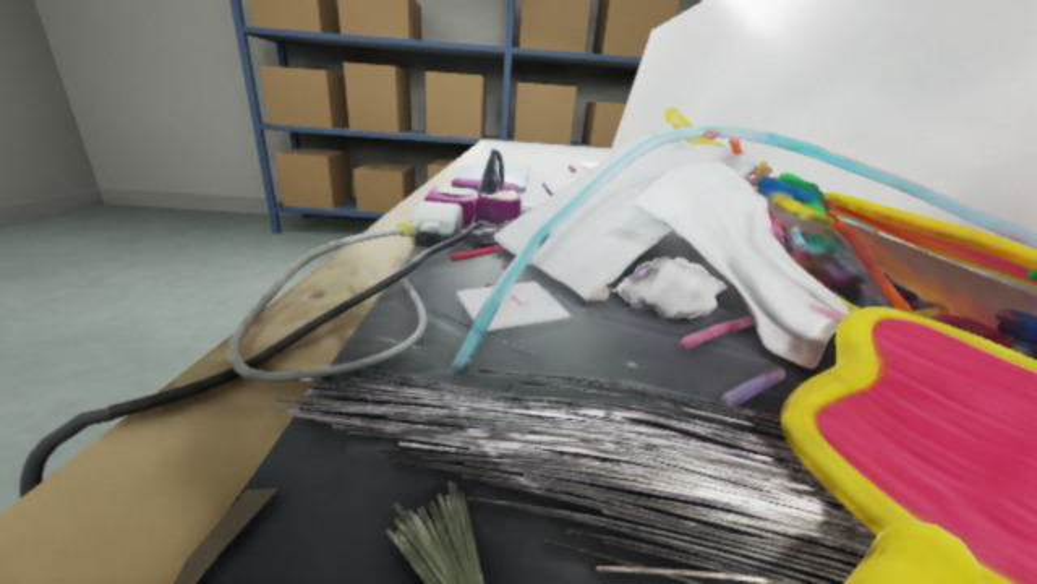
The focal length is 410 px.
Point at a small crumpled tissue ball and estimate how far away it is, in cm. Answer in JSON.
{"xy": [671, 287], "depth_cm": 25.6}
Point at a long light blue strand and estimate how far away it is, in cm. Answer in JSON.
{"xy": [995, 223], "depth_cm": 24.2}
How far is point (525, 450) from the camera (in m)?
0.149
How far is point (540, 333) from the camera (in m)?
0.235
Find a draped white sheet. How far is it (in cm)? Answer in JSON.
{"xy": [725, 218], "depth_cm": 27.5}
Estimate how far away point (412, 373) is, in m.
0.192
